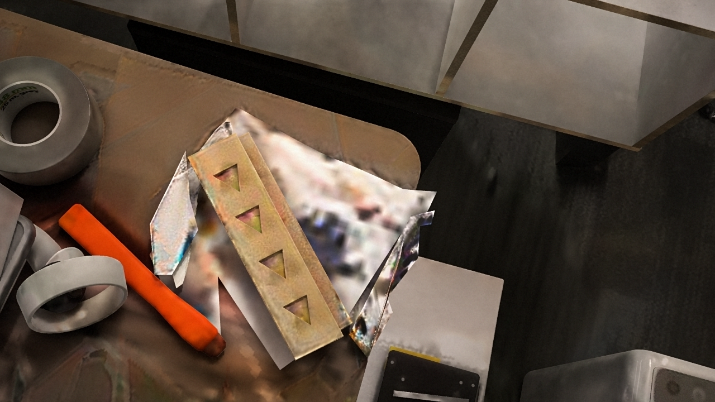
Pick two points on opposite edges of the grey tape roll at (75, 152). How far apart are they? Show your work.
Physical size ≈ 11.8 cm
Edge pixels: (51, 59), (51, 184)
Size in pixels = 184 − 59 = 125 px
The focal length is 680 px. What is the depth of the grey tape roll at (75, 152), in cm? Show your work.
Distance = focal length × physical size / size in pixels = 680 × 11.8 / 125 = 64.2 cm
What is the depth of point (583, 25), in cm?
104.0
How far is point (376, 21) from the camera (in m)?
1.002
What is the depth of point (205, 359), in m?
0.636
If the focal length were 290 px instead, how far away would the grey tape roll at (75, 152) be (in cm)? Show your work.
Distance = focal length × physical size / size in pixels = 290 × 11.8 / 125 = 27.4 cm
